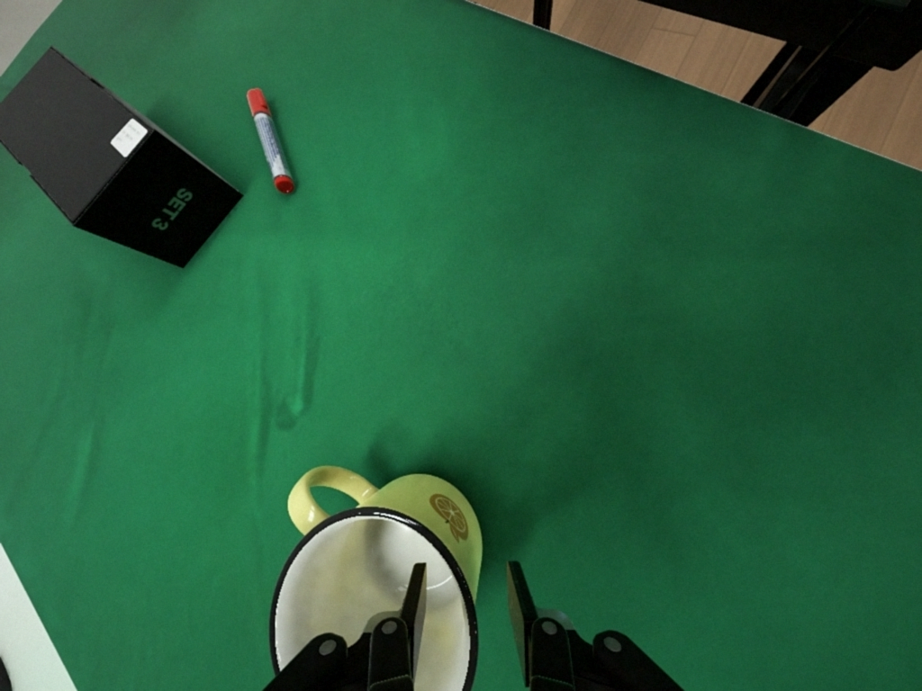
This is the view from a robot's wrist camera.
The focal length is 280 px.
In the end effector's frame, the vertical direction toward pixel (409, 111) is up.
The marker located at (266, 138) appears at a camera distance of 10.9 inches.
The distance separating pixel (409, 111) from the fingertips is 14.8 inches.
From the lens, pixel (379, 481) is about 8.5 inches away.
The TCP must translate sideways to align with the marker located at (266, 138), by 7.7 inches left.
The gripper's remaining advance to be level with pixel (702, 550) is 1.5 inches.
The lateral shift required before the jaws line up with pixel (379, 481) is 2.6 inches left.
